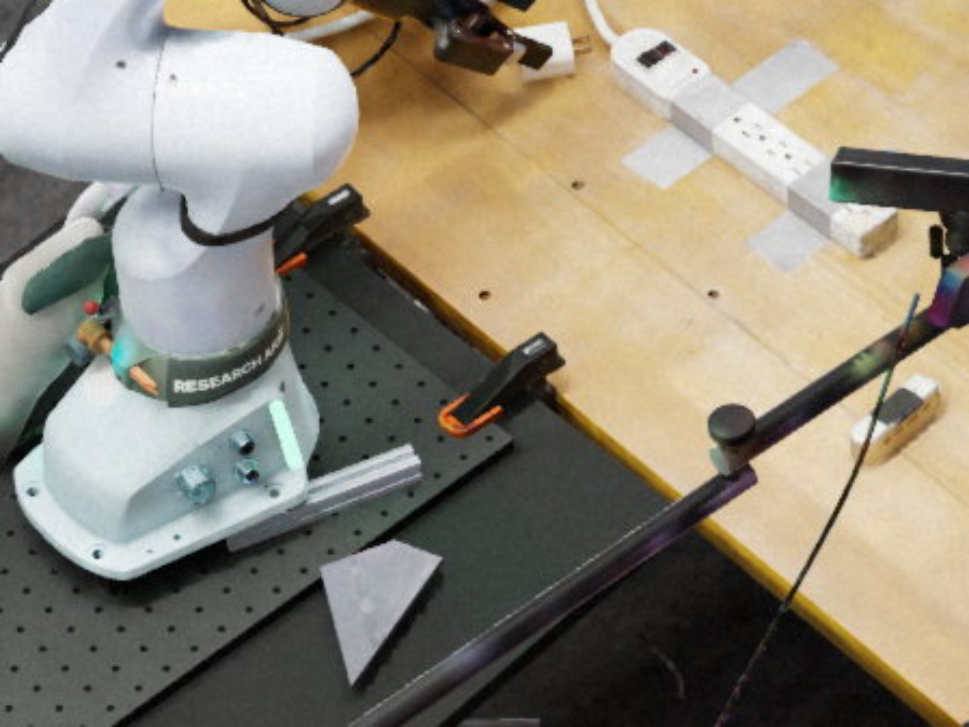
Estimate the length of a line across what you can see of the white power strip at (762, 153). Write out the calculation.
Actual size ≈ 4.9 cm
Endpoints: (745, 176), (783, 125)
Apparent size = √((783 − 745)² + (176 − 125)²) = 64 px
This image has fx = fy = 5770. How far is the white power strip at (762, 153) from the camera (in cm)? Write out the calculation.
Depth = focal length × actual size ÷ apparent size = 5770 × 4.9 ÷ 64 = 441.8 cm
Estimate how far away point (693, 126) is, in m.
4.44
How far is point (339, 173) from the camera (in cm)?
444.3
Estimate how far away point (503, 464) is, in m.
4.21
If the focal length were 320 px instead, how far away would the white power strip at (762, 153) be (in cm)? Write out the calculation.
Depth = focal length × actual size ÷ apparent size = 320 × 4.9 ÷ 64 = 24.5 cm
